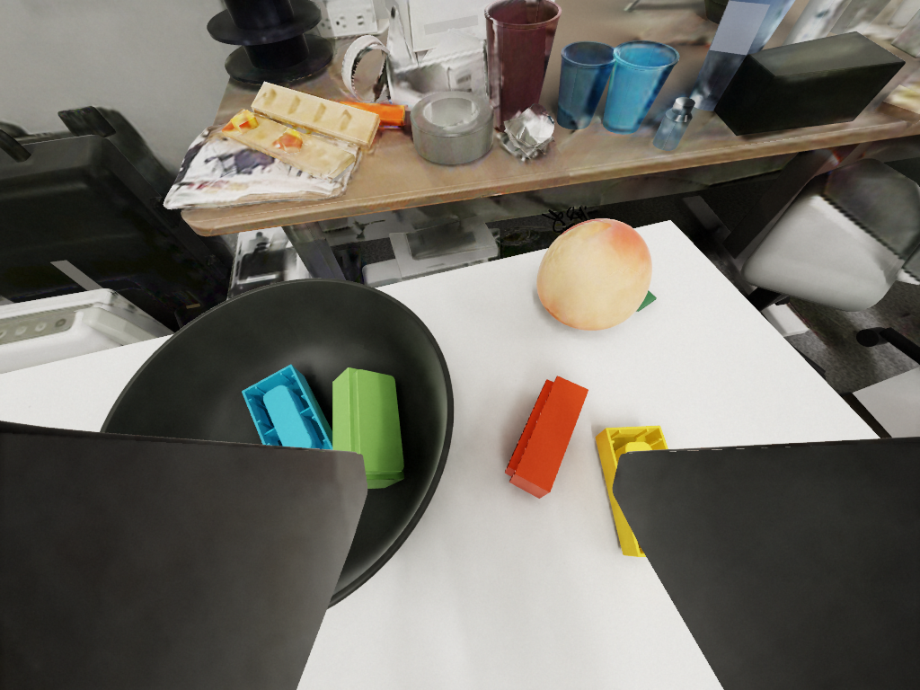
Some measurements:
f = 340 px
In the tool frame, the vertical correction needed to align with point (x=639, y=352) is 4.4 centimeters down.
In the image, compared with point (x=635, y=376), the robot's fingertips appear lower.
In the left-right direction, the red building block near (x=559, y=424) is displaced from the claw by 4.8 centimeters right.
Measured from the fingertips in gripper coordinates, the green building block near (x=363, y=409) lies 6.0 centimeters left, 4.6 centimeters down and 9.4 centimeters forward.
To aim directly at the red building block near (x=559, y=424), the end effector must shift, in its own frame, down.
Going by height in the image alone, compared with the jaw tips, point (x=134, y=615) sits lower.
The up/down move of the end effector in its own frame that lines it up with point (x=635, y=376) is 5.5 centimeters down.
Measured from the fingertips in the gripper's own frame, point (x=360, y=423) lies 5.9 centimeters left, 5.0 centimeters down and 8.7 centimeters forward.
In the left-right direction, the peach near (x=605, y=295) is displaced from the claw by 8.0 centimeters right.
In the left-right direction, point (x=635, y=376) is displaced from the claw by 11.5 centimeters right.
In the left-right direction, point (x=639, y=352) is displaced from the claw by 12.2 centimeters right.
